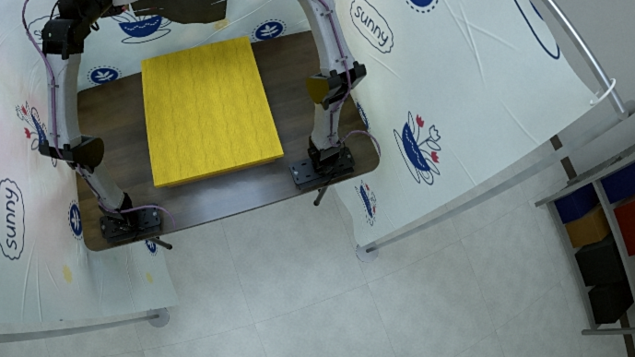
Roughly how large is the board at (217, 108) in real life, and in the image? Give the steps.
Physical size ≈ 38.8 cm
Opposite edges: (146, 126), (266, 96)
Size in pixels = sqrt((266 - 146)^2 + (126 - 96)^2) = 124 px
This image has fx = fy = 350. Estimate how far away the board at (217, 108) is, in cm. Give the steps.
Distance = focal length * physical size / size in pixels = 350 * 38.8 / 124 = 109.5 cm
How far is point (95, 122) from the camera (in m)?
1.091
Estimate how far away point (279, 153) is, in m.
1.007
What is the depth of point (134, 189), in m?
1.008
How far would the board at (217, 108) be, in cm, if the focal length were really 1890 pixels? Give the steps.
Distance = focal length * physical size / size in pixels = 1890 * 38.8 / 124 = 591.4 cm
